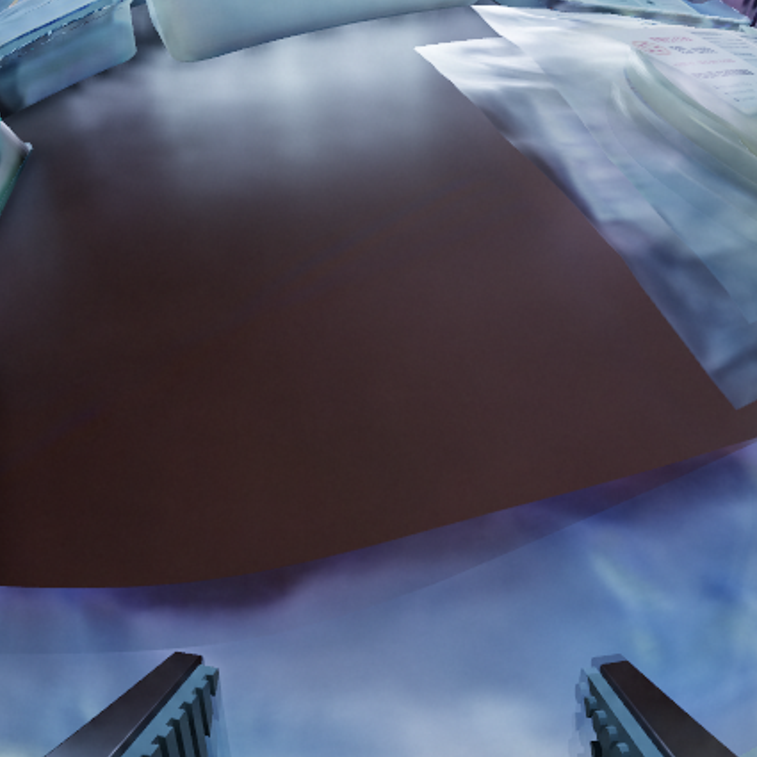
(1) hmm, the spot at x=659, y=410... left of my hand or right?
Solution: right
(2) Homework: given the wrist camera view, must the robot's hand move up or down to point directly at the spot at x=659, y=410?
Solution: up
